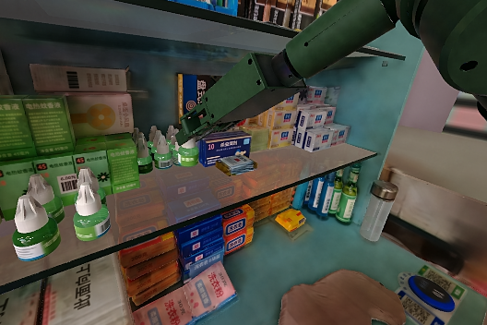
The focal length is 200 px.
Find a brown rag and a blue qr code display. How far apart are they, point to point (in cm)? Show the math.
Brown rag: at (333, 309), depth ≈ 43.0 cm
Blue qr code display: at (431, 306), depth ≈ 46.5 cm
Gap across the image ≈ 25.0 cm
Depth gap = 46.5 - 43.0 = 3.5 cm
Total distance = √(gap across the image² + depth gap²) = √(25.0² + 3.5²) = 25.2 cm
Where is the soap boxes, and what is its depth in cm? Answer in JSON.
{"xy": [276, 121], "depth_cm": 58.6}
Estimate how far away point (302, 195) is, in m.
0.76
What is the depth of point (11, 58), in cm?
36.7
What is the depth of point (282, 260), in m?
0.56
